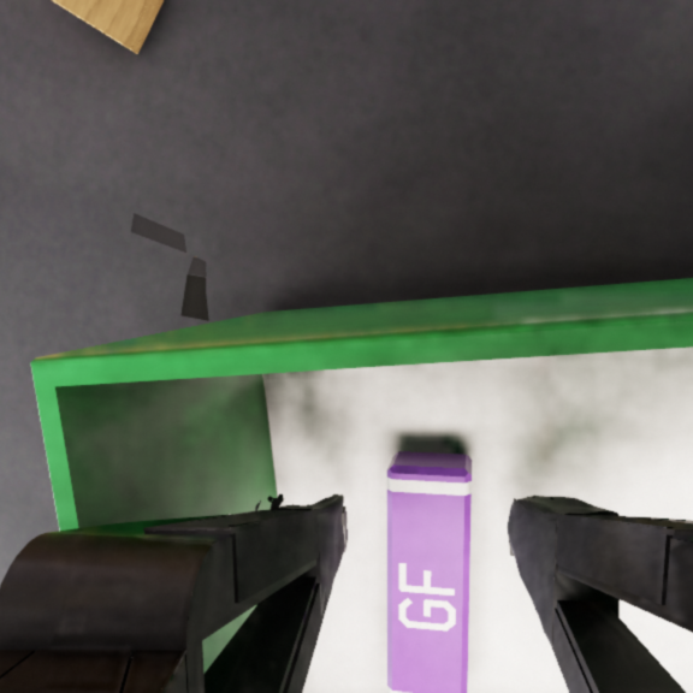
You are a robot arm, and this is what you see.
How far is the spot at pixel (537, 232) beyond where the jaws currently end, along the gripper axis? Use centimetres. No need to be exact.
approximately 3 cm

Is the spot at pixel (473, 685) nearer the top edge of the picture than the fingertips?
no

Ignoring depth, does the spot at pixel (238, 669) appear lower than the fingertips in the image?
yes

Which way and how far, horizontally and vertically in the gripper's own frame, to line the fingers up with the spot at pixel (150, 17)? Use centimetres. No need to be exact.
left 7 cm; up 12 cm

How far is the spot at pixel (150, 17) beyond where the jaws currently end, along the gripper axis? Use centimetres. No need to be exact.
approximately 4 cm

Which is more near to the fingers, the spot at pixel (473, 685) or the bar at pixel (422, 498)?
the bar

